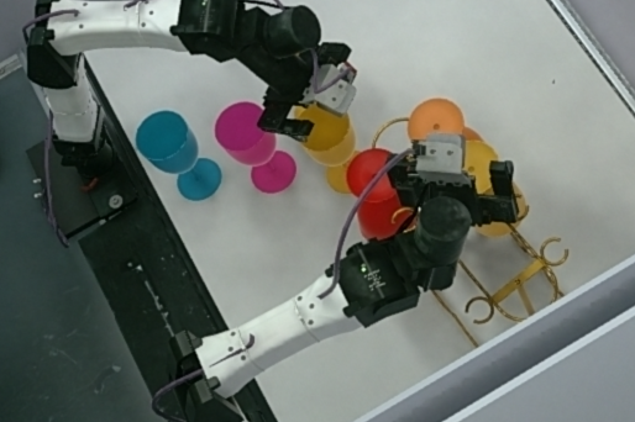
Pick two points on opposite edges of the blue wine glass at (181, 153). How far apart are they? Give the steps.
True size ≈ 6.8 cm
Edges: (164, 171), (196, 139)
Size in pixels = sqrt((196 - 164)^2 + (171 - 139)^2) = 45 px
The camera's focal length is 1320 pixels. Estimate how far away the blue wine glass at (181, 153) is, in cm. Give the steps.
Depth = focal length * true size / size in pixels = 1320 * 6.8 / 45 = 199.5 cm
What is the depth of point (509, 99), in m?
2.072
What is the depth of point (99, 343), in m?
2.046
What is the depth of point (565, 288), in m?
1.939
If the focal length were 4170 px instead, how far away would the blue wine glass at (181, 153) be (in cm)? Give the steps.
Depth = focal length * true size / size in pixels = 4170 * 6.8 / 45 = 630.1 cm
